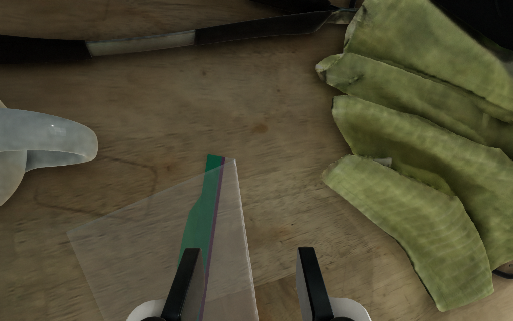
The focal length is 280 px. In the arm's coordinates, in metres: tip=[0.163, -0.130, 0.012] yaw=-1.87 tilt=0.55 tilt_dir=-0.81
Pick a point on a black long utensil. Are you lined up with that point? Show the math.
Black long utensil: pixel (14, 54)
Where the gripper would land: (220, 240)
Error right in the image: about -0.138 m
Error up in the image: about 0.123 m
Image right, in the arm's axes = (cos(yaw), sin(yaw)) = (cos(-1.87), sin(-1.87)) = (-0.295, -0.956)
Image up, in the arm's axes = (-sin(yaw), cos(yaw)) = (0.956, -0.295)
Move = error right * image right + error up * image up = -0.138 * (-0.295, -0.956) + 0.123 * (0.956, -0.295) = (0.158, 0.096) m
Goal = tip + move = (0.163, -0.130) + (0.158, 0.096) = (0.321, -0.034) m
Distance to move = sqrt(0.158^2 + 0.096^2) = 0.185 m
Lined up (within 0.02 m)? 0.185 >= 0.02, so no
